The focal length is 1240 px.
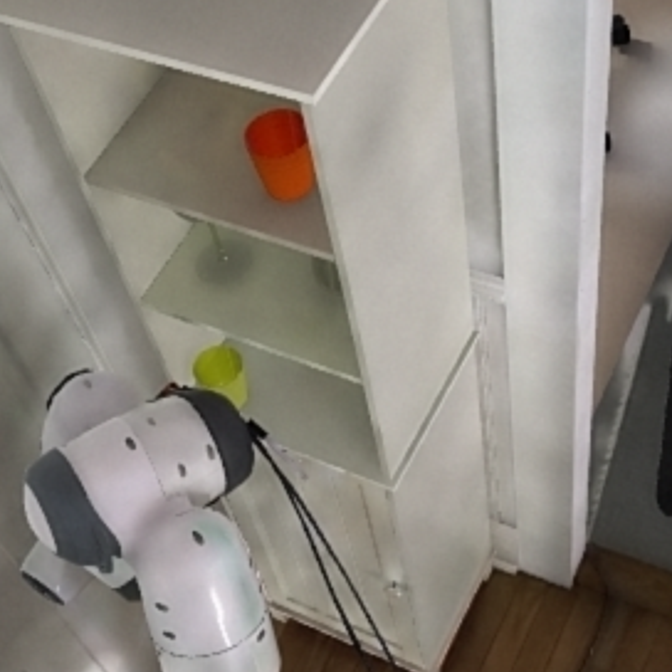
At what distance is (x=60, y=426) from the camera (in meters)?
1.185

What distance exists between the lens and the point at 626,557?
2.553 meters

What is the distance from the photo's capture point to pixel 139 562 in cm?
108.8

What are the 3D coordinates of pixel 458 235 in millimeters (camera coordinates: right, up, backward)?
(166, 135, -1704)

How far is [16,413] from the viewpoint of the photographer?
1.824 meters

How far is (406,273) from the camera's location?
1.566 meters

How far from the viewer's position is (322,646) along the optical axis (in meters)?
2.524

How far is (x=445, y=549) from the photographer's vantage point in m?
2.183

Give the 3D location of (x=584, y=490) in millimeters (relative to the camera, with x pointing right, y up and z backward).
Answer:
(467, -292, -2332)

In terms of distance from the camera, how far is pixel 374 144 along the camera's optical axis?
4.450ft

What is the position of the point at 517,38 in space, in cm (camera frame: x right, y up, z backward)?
(20.6, 33.7, -143.7)

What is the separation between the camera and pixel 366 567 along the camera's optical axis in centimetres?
211.3
